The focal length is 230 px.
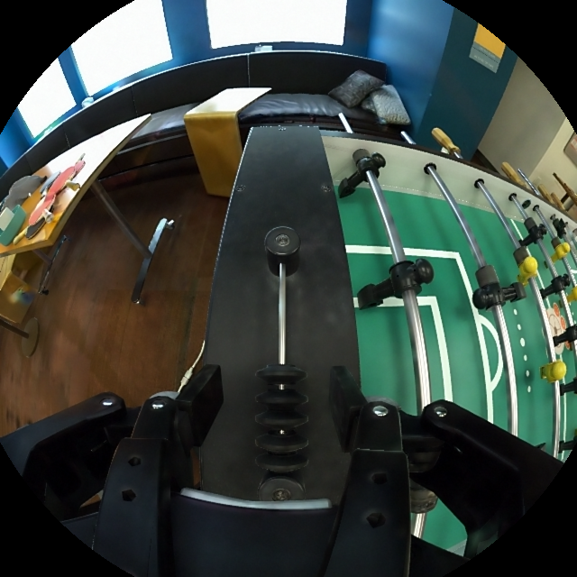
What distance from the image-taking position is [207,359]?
0.153 meters

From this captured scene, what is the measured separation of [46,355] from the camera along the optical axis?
0.892 m

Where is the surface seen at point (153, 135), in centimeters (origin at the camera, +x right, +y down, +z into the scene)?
(-100.9, -114.4, 119.9)

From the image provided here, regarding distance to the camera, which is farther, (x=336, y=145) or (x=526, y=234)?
(x=526, y=234)

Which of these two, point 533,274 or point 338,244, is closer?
point 338,244

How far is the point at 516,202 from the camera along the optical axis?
324 mm

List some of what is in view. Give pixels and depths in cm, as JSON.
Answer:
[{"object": "side table", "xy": [220, 110], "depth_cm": 87.5}, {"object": "foosball rod", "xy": [402, 273], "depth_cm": 21.6}, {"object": "score bead", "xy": [284, 376], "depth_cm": 11.7}]

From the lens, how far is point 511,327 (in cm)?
26.9

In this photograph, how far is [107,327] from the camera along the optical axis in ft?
3.335

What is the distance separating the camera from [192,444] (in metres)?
0.061

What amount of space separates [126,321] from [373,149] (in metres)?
1.354

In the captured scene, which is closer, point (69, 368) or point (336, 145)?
point (336, 145)

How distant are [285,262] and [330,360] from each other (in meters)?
0.077

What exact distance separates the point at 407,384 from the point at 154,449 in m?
0.295

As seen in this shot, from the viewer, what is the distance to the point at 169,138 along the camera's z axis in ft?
4.066

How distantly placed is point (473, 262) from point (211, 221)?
1.377 m

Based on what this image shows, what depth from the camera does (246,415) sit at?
136 millimetres

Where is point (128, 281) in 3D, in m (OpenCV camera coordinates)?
(-0.991, -0.042, 1.152)
